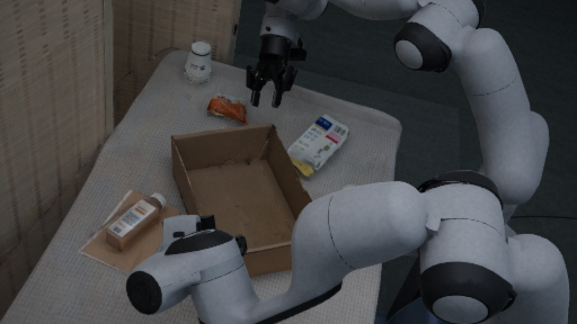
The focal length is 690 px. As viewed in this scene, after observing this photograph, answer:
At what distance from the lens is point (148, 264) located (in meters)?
1.05

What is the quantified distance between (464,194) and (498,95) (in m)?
0.49

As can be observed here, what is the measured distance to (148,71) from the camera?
218.1 centimetres

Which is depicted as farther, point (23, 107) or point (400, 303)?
point (400, 303)

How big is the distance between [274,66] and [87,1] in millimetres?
468

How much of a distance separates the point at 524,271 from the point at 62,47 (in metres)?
1.02

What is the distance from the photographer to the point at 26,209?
162.1 cm

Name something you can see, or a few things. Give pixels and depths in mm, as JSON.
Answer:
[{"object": "brown drink bottle", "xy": [124, 235], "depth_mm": 1496}, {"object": "orange snack bag", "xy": [237, 105], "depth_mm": 1895}]

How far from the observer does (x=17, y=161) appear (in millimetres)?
1497

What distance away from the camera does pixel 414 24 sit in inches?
52.42

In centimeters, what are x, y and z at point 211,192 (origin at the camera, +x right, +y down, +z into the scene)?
(-19.0, 7.6, 168.6)

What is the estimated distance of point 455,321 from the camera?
857 mm

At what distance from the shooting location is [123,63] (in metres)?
2.17

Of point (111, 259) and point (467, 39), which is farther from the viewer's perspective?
point (111, 259)

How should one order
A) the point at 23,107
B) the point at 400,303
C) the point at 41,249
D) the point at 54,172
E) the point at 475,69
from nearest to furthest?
the point at 475,69 < the point at 23,107 < the point at 54,172 < the point at 41,249 < the point at 400,303

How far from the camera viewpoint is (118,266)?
58.85 inches

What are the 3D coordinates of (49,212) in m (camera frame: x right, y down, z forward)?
(-0.597, 0.125, 1.709)

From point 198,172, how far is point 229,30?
1.721ft
